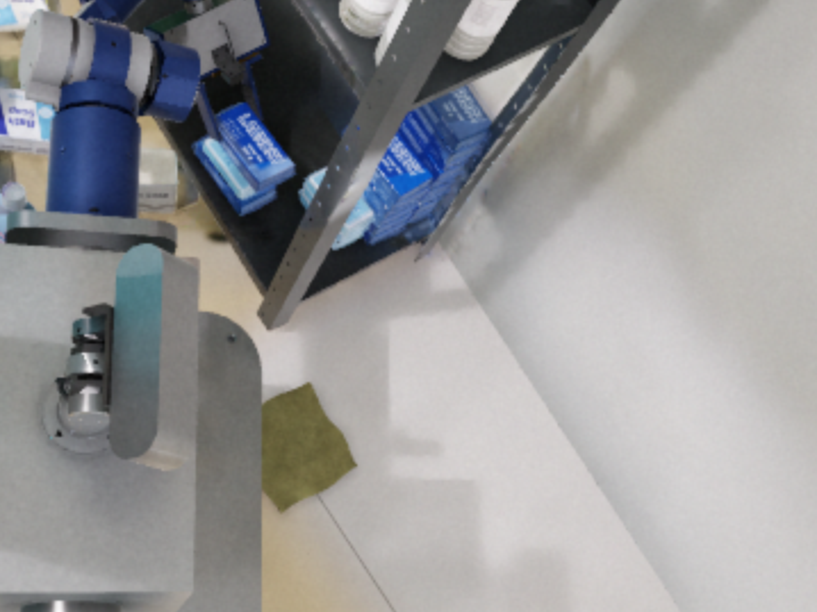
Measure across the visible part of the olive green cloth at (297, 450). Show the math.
Real size ≈ 15.7 cm
Endpoints: (270, 398), (319, 493)
Size in the image = √((319 - 270)² + (493 - 398)²) = 107 px
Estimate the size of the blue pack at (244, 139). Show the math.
Real size ≈ 13.2 cm
Endpoints: (222, 109), (278, 184)
Size in the image = √((278 - 222)² + (184 - 109)²) = 94 px
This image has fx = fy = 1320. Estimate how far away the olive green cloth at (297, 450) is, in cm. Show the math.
Distance from the camera = focal length × real size / size in the image = 1320 × 15.7 / 107 = 193.7 cm
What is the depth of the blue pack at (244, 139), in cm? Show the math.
Distance from the camera = focal length × real size / size in the image = 1320 × 13.2 / 94 = 185.4 cm
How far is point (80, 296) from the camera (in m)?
1.08
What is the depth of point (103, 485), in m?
1.03
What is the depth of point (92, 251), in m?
1.09
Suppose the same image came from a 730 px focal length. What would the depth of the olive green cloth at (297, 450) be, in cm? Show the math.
Distance from the camera = focal length × real size / size in the image = 730 × 15.7 / 107 = 107.1 cm
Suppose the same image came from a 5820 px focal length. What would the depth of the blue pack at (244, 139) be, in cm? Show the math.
Distance from the camera = focal length × real size / size in the image = 5820 × 13.2 / 94 = 817.3 cm
